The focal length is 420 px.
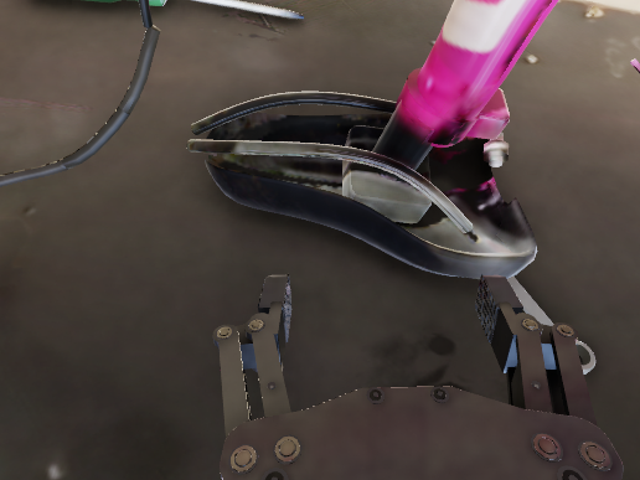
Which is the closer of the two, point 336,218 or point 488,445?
point 488,445

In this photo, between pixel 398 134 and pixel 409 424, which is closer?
pixel 409 424

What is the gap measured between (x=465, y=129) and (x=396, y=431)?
4.71 inches

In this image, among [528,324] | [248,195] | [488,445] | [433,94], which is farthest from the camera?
[248,195]

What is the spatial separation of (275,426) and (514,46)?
13.5cm

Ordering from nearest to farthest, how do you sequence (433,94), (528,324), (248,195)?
(528,324) → (433,94) → (248,195)

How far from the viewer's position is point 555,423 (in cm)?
10.4

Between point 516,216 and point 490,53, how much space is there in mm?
102

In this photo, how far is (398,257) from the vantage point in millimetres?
215

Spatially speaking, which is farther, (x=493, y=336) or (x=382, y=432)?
(x=493, y=336)

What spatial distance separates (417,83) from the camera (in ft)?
0.550

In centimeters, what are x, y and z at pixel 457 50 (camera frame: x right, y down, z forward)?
(4.8, -6.7, 14.2)

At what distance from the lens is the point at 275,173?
0.751 feet

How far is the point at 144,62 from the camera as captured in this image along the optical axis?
0.507 feet

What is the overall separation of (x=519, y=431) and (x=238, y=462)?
66mm

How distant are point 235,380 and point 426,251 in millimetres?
108

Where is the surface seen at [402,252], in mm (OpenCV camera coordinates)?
(40, 5, 204)

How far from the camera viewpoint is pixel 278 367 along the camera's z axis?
124 mm

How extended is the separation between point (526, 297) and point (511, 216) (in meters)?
0.048

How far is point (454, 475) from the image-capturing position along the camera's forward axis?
0.315 feet

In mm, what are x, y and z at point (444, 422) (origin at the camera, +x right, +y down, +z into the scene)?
(30, 44, 106)

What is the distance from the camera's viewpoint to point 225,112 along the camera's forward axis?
7.79 inches

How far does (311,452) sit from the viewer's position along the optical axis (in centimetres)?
10.2
